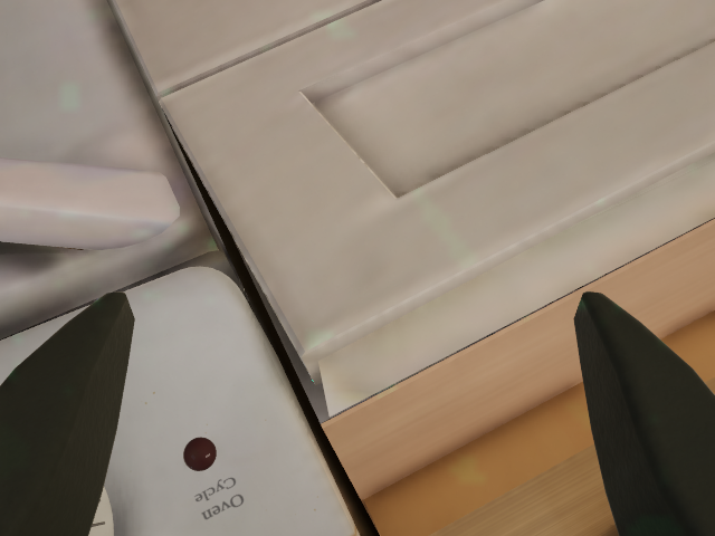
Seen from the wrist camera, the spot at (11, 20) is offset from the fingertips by one hundred sixty-eight millimetres to the left.
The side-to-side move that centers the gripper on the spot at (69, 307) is ninety-six millimetres to the left.
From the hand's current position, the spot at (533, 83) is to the right.
